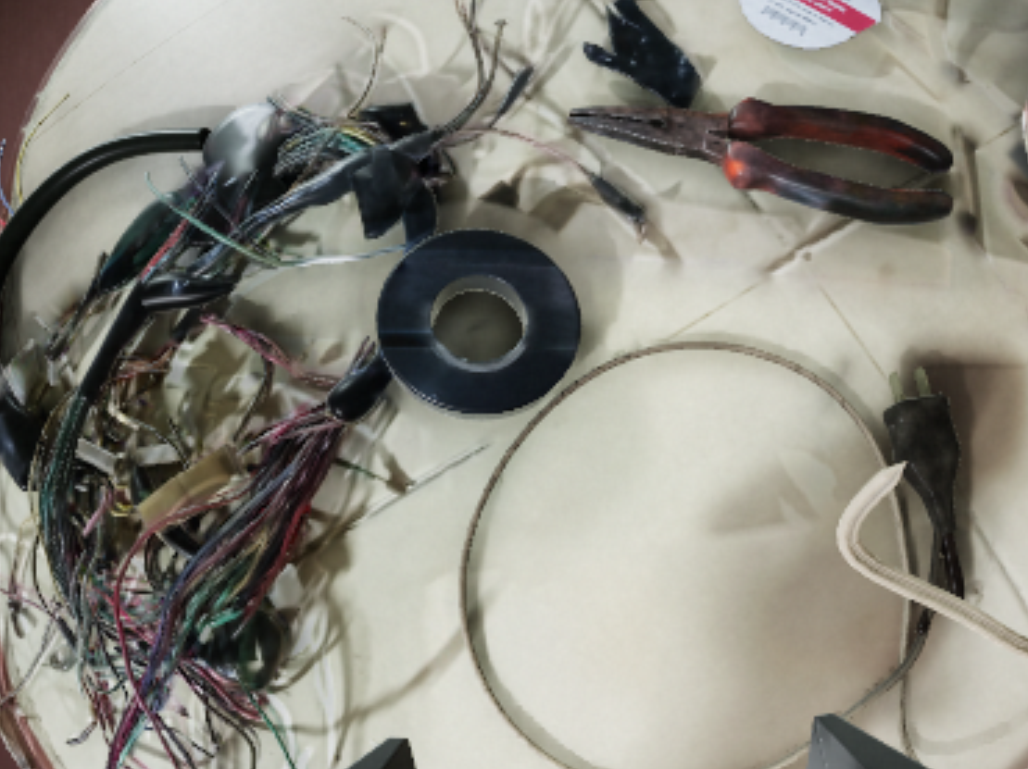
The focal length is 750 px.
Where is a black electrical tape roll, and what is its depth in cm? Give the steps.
Location: (545, 356)
Endpoints: (375, 324), (580, 324)
Size in the image = 580 - 375 = 205 px
Physical size ~ 7.5 cm
Depth = focal length * physical size / size in the image = 750 * 7.5 / 205 = 27.4 cm
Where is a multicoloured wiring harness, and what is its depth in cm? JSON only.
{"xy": [237, 184], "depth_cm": 29.2}
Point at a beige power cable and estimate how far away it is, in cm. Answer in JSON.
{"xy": [893, 581], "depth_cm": 15.1}
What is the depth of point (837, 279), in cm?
29.2
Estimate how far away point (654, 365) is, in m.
0.29
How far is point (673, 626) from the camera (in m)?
0.26
